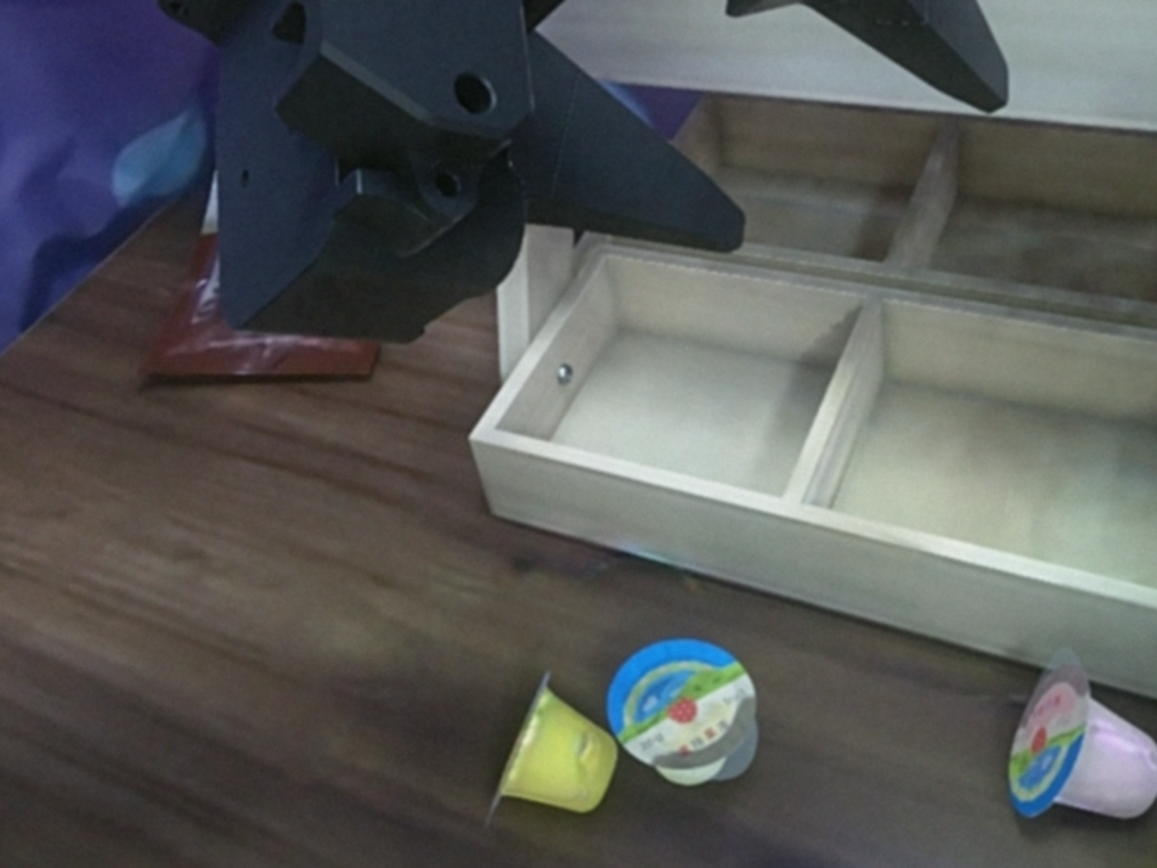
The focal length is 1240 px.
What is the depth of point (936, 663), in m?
0.447
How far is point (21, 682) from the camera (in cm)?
51.8
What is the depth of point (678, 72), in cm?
42.5
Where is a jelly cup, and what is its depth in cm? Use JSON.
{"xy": [694, 727], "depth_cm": 40.8}
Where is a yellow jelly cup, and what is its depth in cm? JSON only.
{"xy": [546, 741], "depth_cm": 41.2}
